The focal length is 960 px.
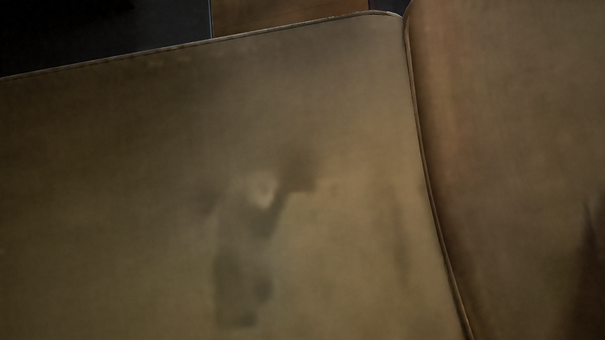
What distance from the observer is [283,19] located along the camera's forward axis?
1.305 metres

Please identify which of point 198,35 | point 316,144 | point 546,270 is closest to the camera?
point 546,270

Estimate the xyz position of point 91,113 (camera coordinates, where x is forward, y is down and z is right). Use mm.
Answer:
(826, -49, -181)

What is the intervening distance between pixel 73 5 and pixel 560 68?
0.611 metres

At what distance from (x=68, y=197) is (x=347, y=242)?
0.774ft

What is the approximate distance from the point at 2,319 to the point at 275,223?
0.234 metres

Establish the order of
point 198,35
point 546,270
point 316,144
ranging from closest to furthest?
point 546,270 < point 316,144 < point 198,35

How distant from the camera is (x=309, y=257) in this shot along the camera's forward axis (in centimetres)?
78.3

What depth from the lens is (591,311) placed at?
745 millimetres

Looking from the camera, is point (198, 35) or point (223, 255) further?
point (198, 35)

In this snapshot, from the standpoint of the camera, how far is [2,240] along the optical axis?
798 millimetres

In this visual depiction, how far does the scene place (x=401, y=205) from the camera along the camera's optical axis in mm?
794

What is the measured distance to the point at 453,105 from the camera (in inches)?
31.61

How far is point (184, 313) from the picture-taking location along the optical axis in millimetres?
775

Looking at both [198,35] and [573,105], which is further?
[198,35]

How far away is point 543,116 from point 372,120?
0.141 meters

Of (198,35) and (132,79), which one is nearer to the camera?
(132,79)

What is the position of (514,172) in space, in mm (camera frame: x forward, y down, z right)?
(781, 2, 172)

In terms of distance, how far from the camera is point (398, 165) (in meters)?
0.802

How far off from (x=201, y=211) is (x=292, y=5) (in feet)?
1.898

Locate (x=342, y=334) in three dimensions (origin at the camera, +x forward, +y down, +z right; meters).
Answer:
(0.769, 0.131, 0.032)

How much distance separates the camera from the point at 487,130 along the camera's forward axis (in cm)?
79.4

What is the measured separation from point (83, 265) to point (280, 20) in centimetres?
60.8
